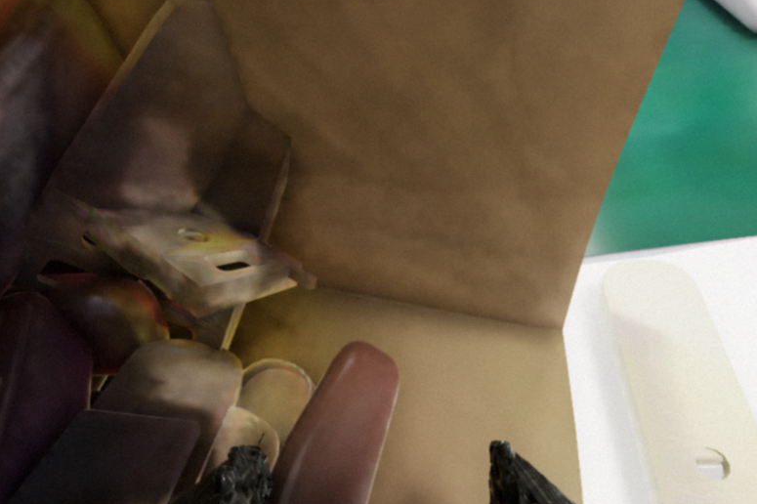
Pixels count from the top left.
I'd like to know the vertical offset, gripper frame, from my fingers' line to the spot at pixel 155,166. Measured in the wrist cam image, the spot at pixel 155,166's vertical distance from the end effector's aim line is 2.1 inches up.
Please estimate the fingertips' distance from the spot at pixel 207,451. Distance from the claw tips to the spot at pixel 207,451 is estimated at 2.3 inches.
My fingers vs the spot at pixel 155,166: how far apart, left to right? The lateral shift required before the jaws line up with the spot at pixel 155,166 is 2.6 inches left.
